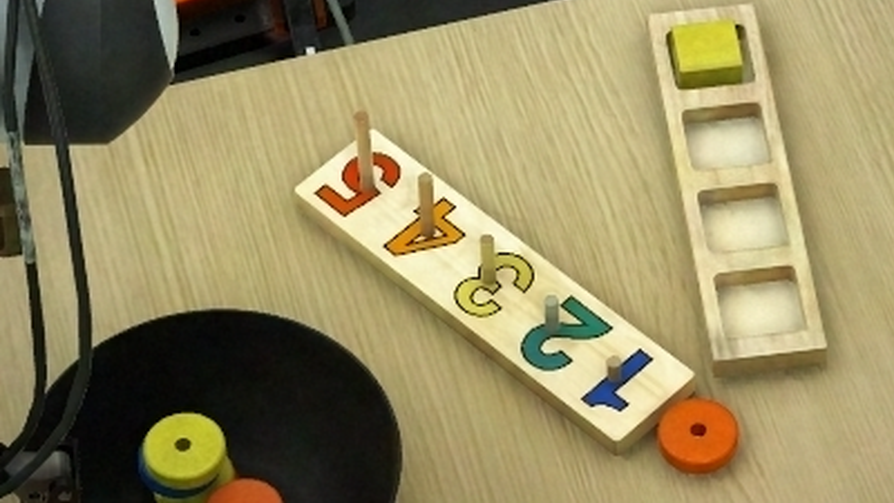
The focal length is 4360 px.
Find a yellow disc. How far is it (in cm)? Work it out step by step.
Location: (193, 437)
Endpoints: (143, 451), (225, 451)
Size in the image = 225 - 143 = 82 px
Actual size ≈ 3.7 cm
Distance from the camera = focal length * actual size / size in the image = 4360 * 3.7 / 82 = 196.7 cm
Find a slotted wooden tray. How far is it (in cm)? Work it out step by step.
Location: (758, 300)
Endpoints: (679, 200), (790, 179)
Size in the image = sqrt((790 - 679)^2 + (200 - 179)^2) = 113 px
Actual size ≈ 5.5 cm
Distance from the camera = focal length * actual size / size in the image = 4360 * 5.5 / 113 = 212.2 cm
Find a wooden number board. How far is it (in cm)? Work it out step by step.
Location: (403, 242)
Endpoints: (458, 335), (529, 246)
Size in the image = sqrt((529 - 458)^2 + (335 - 246)^2) = 114 px
Actual size ≈ 5.6 cm
Distance from the camera = focal length * actual size / size in the image = 4360 * 5.6 / 114 = 214.2 cm
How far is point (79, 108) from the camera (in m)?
1.671
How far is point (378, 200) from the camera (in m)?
2.090
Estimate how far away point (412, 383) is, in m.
2.037
